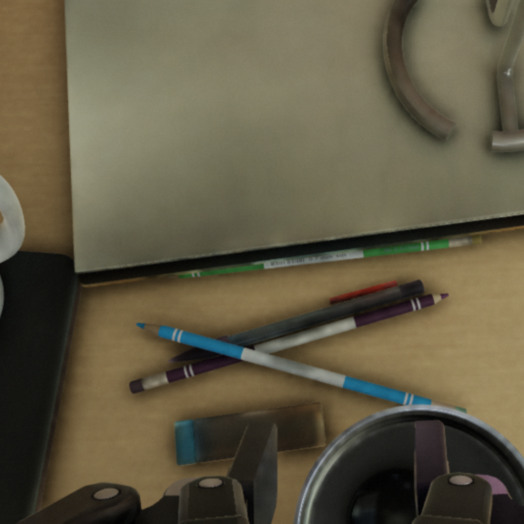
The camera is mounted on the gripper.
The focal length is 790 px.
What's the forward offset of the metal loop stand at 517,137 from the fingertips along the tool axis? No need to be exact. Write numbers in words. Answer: Twenty-seven centimetres.
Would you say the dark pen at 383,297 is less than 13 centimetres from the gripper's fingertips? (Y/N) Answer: N.
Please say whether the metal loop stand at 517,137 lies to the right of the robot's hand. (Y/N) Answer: Y.
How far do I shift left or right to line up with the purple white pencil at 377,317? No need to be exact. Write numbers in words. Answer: Right: one centimetre.
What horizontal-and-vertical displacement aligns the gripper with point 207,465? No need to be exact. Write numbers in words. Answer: Left: eight centimetres, then down: nine centimetres.
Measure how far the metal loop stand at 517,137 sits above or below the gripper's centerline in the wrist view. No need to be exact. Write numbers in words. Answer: Up: eight centimetres.
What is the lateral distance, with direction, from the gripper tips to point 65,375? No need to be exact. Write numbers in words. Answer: Left: seventeen centimetres.
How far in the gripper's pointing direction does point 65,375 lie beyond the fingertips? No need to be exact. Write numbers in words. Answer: Twenty-four centimetres.
